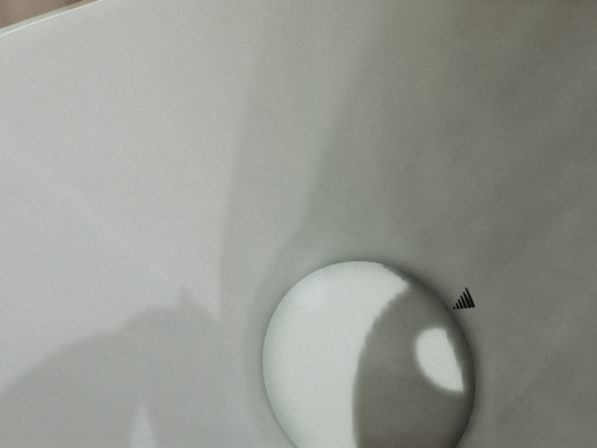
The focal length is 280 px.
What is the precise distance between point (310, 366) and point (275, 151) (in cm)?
6.5

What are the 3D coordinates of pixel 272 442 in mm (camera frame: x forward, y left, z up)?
(63, 6, -48)

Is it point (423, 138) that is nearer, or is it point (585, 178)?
point (585, 178)

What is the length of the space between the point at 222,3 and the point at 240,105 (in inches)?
0.70

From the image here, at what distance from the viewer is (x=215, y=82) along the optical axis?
58 mm

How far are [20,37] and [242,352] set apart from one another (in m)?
0.07

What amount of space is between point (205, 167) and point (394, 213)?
0.189 ft

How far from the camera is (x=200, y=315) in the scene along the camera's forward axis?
0.204ft

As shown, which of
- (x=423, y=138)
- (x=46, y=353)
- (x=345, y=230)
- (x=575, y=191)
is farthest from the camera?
(x=345, y=230)

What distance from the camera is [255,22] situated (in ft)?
0.18

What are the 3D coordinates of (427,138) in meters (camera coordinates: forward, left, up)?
(0.069, -0.032, 0.021)

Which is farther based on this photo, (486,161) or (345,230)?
(345,230)

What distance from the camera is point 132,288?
45 millimetres

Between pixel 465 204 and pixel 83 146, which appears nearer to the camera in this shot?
pixel 83 146

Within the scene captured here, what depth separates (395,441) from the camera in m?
0.07

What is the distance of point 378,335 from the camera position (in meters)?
0.09

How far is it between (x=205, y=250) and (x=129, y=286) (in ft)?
0.07

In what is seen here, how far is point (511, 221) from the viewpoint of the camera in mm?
63

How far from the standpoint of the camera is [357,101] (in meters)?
0.07

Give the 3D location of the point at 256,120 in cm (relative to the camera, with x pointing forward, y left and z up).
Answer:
(6.7, 1.0, 2.4)

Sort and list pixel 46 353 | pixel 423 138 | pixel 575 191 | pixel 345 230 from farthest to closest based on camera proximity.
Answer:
pixel 345 230, pixel 423 138, pixel 575 191, pixel 46 353

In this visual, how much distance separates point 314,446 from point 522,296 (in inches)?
2.50

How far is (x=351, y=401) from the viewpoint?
7.9 cm
